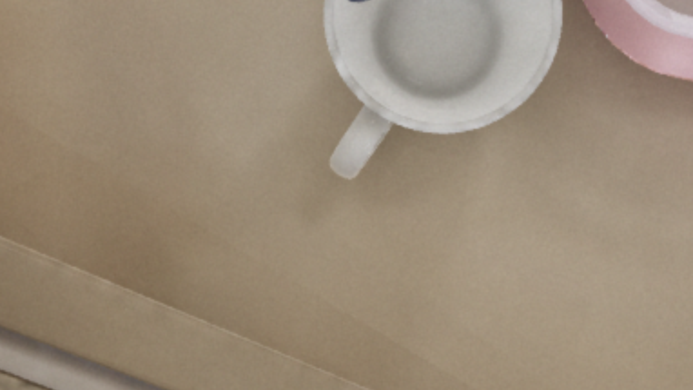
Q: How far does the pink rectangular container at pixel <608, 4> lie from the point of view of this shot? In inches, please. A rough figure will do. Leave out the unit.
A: 36
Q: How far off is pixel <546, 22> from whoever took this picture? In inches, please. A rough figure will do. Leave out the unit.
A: 35
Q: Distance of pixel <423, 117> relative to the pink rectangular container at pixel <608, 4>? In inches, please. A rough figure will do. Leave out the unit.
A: 4
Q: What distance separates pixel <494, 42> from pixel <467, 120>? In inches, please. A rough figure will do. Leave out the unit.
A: 3
